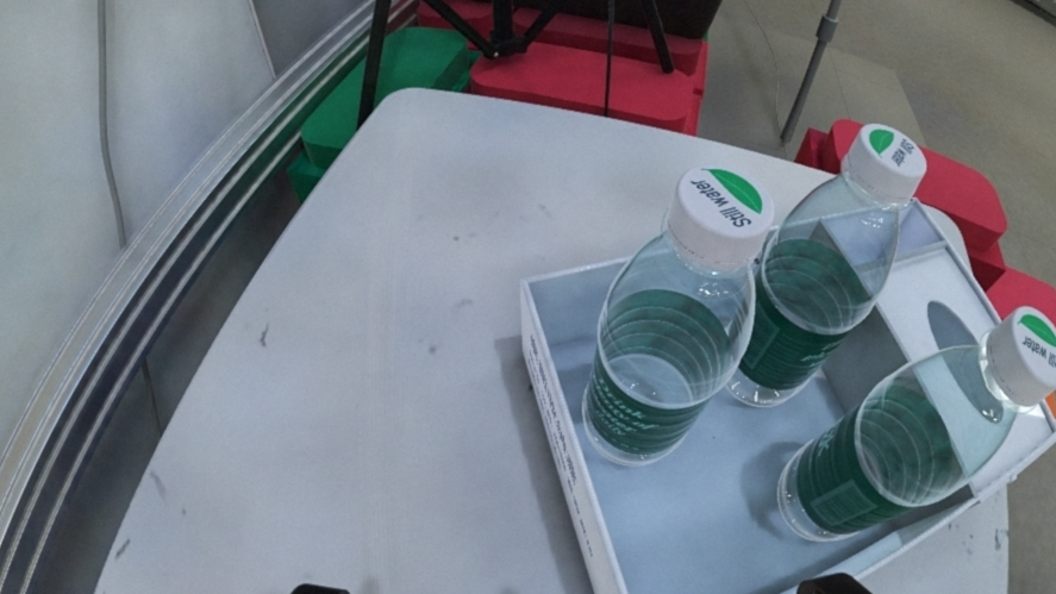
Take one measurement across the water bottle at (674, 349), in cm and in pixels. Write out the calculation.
Actual size: about 5.8 cm
Endpoints: (599, 318), (733, 374)
Size in pixels = sqrt((733 - 599)^2 + (374 - 318)^2) = 145 px
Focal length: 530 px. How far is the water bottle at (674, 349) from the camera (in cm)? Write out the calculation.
Distance from the camera = focal length * actual size / size in pixels = 530 * 5.8 / 145 = 21.2 cm
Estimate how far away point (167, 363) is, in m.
0.519
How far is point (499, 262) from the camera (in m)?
0.379
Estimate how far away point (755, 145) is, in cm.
129.6
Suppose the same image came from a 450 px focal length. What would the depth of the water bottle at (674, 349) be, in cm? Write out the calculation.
Distance from the camera = focal length * actual size / size in pixels = 450 * 5.8 / 145 = 18.0 cm
